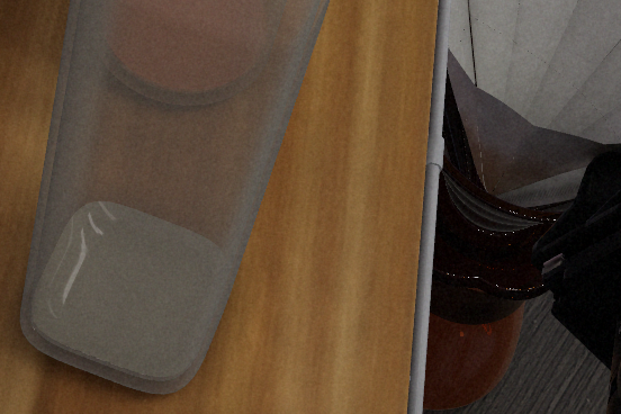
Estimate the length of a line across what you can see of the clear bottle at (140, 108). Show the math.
Real span ≈ 4.7 cm
Edges: (57, 80), (277, 154)
Span in the image = √((277 - 57)² + (154 - 80)²) = 232 px
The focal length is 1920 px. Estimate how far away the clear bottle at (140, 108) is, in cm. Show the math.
Distance = focal length · real span / span in the image = 1920 · 4.7 / 232 = 38.9 cm
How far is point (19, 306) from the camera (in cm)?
47.7
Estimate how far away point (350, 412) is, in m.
0.48
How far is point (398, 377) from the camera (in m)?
0.49
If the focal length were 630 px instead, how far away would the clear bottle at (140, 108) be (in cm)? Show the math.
Distance = focal length · real span / span in the image = 630 · 4.7 / 232 = 12.8 cm
